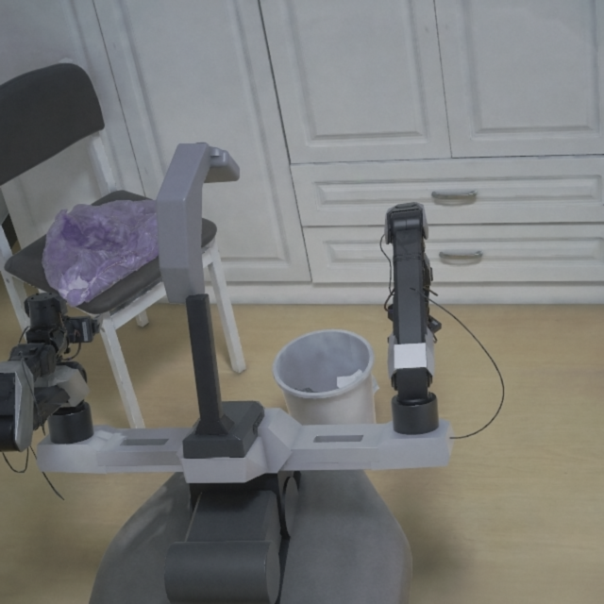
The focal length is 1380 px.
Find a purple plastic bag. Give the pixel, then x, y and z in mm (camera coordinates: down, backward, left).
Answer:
(115,230), at (-163, -3159, 426)

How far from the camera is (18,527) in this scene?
315.4 centimetres

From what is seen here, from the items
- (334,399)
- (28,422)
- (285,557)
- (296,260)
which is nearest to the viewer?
(28,422)

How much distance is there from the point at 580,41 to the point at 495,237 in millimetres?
566

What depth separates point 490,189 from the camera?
129.86 inches

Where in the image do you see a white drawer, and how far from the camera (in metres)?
[569,183], 3.246 metres

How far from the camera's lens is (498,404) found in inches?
127.03

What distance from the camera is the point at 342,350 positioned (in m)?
3.177

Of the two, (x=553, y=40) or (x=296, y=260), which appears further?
(x=296, y=260)

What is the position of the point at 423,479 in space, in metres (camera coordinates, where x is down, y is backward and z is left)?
(0.395, -3.067, -0.269)

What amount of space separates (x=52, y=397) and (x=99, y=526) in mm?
699

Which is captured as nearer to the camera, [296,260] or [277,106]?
[277,106]

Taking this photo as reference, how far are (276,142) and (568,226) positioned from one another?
0.732 metres

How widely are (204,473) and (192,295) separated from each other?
1.057ft

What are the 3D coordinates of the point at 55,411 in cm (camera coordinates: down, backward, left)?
(20.9, -262.8, 46.9)

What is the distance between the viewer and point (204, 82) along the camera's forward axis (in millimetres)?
3291

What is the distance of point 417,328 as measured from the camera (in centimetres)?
251.3

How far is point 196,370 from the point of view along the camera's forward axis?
240.2 cm

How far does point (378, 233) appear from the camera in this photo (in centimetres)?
345.6
